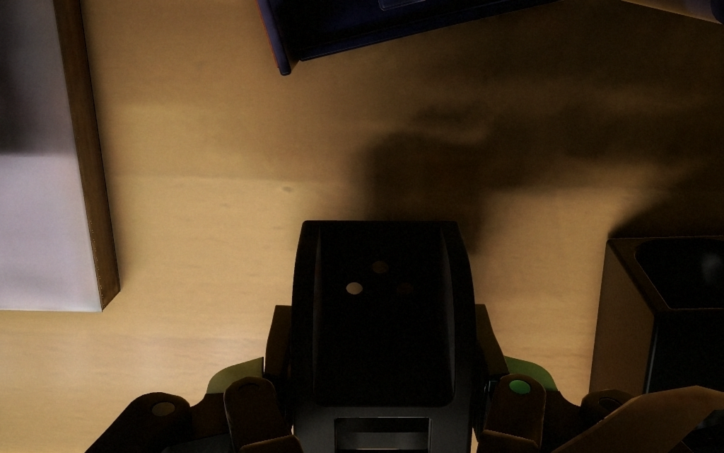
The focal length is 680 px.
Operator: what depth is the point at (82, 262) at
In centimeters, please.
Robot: 20.6 cm
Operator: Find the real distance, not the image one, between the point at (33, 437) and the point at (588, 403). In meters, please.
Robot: 0.208 m
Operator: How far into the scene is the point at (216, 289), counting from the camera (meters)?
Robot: 0.227 m
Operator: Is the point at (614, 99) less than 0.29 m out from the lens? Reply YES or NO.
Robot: YES
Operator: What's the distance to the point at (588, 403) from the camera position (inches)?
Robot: 5.8 in
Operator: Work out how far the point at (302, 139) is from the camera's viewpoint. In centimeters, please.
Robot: 20.5 cm
